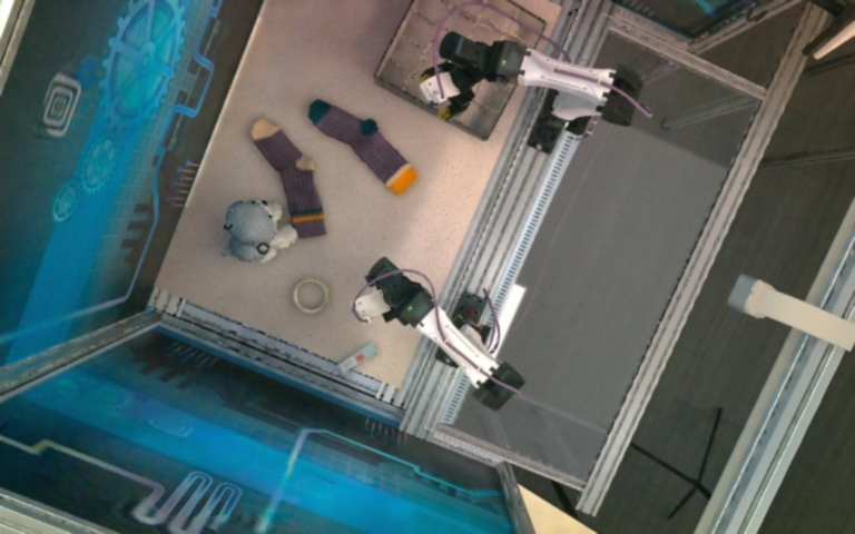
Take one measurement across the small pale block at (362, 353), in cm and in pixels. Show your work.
Actual span ≈ 11.2 cm
Opposite edges: (340, 369), (374, 345)
Span in the image = √((374 − 340)² + (369 − 345)²) = 42 px
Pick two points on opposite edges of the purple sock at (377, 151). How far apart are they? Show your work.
Actual span ≈ 32.1 cm
Opposite edges: (317, 100), (413, 182)
Span in the image = √((413 − 317)² + (182 − 100)²) = 126 px
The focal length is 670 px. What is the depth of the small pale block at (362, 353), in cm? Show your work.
Depth = focal length × actual span ÷ span in the image = 670 × 11.2 ÷ 42 = 178.7 cm
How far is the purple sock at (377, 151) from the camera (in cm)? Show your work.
Depth = focal length × actual span ÷ span in the image = 670 × 32.1 ÷ 126 = 170.7 cm
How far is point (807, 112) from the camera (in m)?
2.53
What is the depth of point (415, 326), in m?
1.38
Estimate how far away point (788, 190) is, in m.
2.55
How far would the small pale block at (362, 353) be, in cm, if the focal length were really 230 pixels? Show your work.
Depth = focal length × actual span ÷ span in the image = 230 × 11.2 ÷ 42 = 61.3 cm
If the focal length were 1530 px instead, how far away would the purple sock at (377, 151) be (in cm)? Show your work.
Depth = focal length × actual span ÷ span in the image = 1530 × 32.1 ÷ 126 = 389.8 cm
